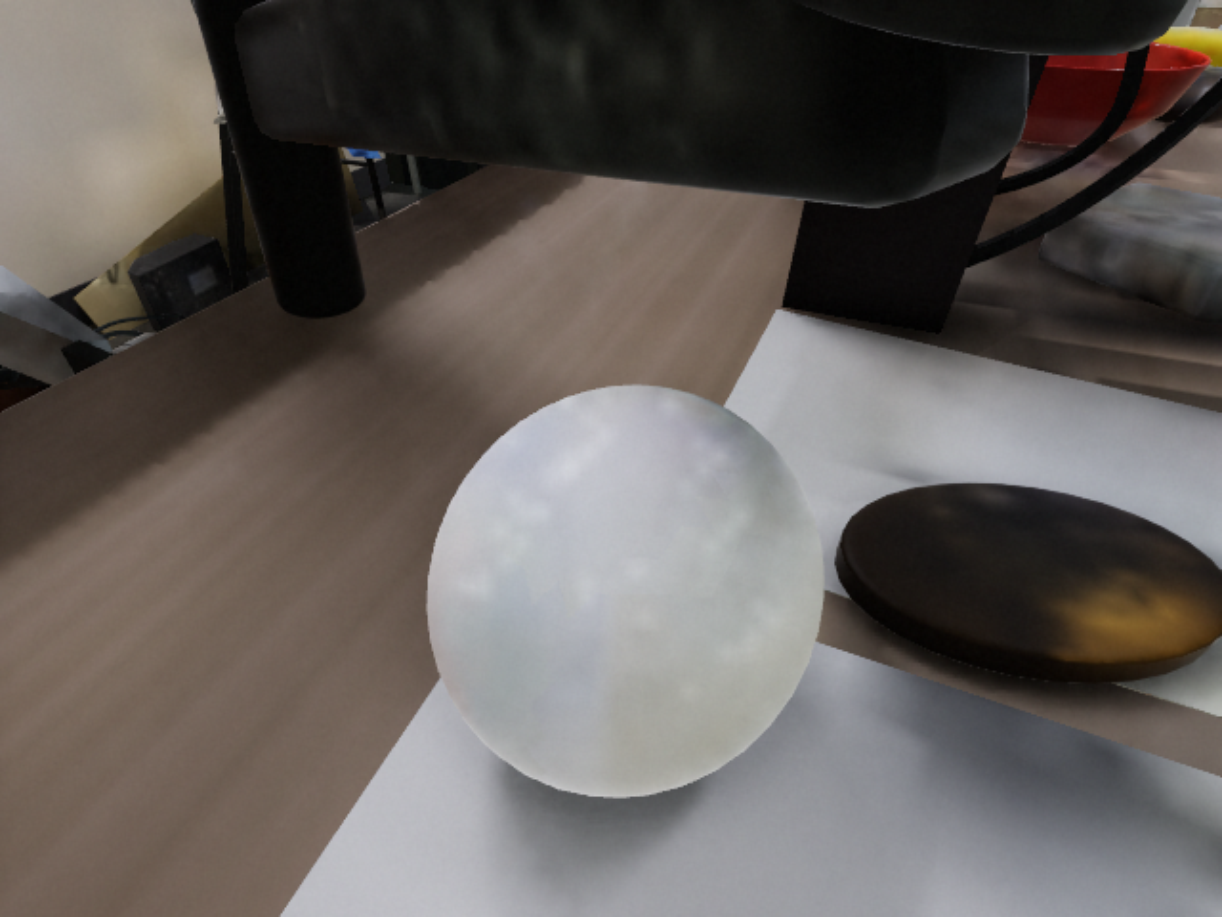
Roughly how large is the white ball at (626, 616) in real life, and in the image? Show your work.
Actual size ~ 6.2 cm
Edge pixels: (626, 385), (626, 796)
Size in the image = 796 - 385 = 411 px
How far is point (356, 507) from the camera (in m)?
0.19
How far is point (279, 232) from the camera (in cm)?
25.7
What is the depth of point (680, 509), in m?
0.10
